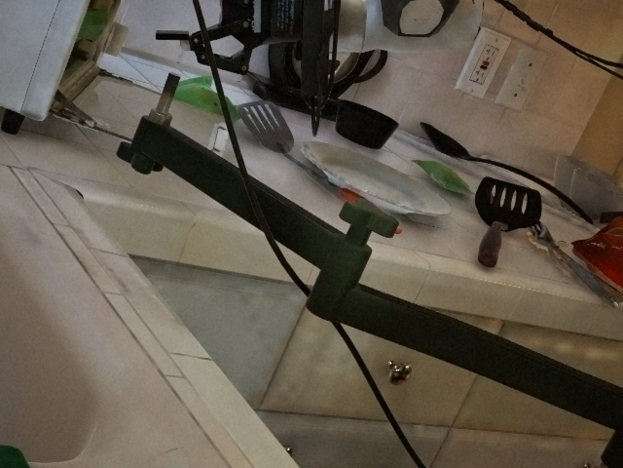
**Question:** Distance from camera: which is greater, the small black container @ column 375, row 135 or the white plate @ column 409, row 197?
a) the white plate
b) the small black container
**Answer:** b

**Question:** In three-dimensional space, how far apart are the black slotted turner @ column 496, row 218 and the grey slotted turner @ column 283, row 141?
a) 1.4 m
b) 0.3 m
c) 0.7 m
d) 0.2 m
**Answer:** b

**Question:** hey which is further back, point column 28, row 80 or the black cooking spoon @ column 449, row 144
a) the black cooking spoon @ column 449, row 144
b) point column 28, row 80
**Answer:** a

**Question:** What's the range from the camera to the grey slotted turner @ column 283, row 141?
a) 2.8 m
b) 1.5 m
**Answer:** b

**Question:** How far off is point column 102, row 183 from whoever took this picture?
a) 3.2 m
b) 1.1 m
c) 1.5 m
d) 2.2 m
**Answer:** b

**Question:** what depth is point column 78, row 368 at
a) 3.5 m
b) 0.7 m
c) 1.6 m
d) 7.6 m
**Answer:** b

